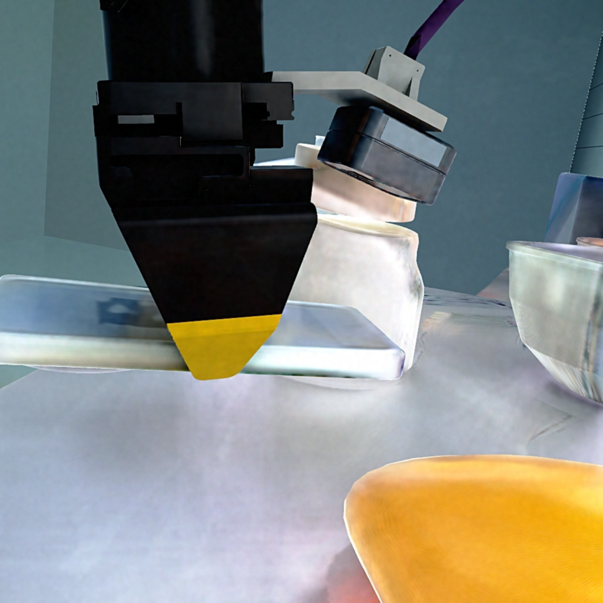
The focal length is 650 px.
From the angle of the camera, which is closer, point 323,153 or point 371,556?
point 371,556

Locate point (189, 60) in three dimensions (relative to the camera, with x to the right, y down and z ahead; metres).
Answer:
(-0.036, -0.078, 0.212)

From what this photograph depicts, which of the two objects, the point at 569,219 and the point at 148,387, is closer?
the point at 148,387

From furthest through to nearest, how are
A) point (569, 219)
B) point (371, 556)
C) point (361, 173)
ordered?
point (569, 219), point (361, 173), point (371, 556)

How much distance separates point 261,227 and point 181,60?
64 millimetres

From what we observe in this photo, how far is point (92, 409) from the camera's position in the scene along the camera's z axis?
29.7 centimetres

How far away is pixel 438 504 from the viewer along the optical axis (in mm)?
174

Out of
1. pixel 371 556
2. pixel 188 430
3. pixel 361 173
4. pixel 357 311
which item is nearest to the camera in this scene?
pixel 371 556

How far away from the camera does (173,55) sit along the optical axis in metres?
0.211

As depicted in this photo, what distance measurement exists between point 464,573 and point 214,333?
9.7 cm

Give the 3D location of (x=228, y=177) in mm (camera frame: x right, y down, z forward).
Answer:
(-22, -37, 193)

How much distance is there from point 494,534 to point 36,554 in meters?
0.134

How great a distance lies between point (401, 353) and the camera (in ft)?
0.833

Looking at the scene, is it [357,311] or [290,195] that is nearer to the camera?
[290,195]

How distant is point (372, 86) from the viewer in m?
0.230

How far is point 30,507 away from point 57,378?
113 mm

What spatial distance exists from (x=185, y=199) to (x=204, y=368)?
0.059m

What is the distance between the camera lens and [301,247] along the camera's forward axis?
20.1 centimetres

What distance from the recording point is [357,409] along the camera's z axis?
1.115 ft

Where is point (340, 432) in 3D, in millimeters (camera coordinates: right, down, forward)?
(18, 62, 310)

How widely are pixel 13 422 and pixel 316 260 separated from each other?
184 mm

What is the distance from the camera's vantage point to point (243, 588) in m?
0.196

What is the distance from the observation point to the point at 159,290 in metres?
0.192
